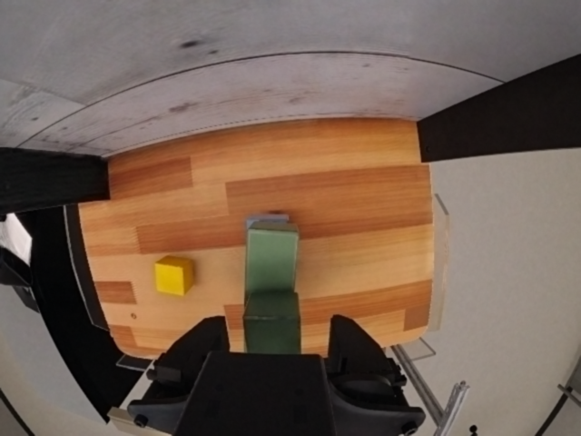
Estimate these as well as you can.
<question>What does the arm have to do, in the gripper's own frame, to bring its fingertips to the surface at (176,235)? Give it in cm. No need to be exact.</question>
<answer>left 11 centimeters, up 3 centimeters, forward 11 centimeters</answer>
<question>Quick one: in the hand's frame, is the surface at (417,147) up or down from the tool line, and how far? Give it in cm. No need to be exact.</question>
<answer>up 11 centimeters</answer>
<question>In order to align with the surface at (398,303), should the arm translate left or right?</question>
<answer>right</answer>
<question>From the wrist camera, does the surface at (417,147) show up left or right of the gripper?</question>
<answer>right</answer>
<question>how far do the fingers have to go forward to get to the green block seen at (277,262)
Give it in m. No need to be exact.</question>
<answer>approx. 0.02 meters</answer>
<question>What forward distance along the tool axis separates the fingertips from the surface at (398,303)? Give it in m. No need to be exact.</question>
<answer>approx. 0.11 meters</answer>
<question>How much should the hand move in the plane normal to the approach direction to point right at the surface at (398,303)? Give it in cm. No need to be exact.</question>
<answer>right 12 centimeters, down 5 centimeters</answer>
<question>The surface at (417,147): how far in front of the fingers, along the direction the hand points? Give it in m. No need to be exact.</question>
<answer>approx. 0.11 meters</answer>
